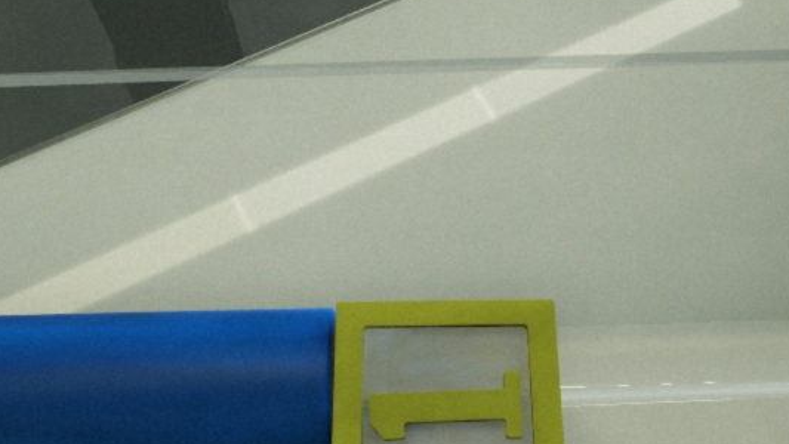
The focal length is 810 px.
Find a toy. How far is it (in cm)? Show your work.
Pixel: (427, 418)
Opposite edges: (333, 420), (562, 420)
Span in the image = 562 - 333 = 229 px
Actual span ≈ 2.9 cm
Distance = focal length × actual span / span in the image = 810 × 2.9 / 229 = 10.3 cm
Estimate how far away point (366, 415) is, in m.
0.10
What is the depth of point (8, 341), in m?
0.11
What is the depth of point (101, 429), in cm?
10.2
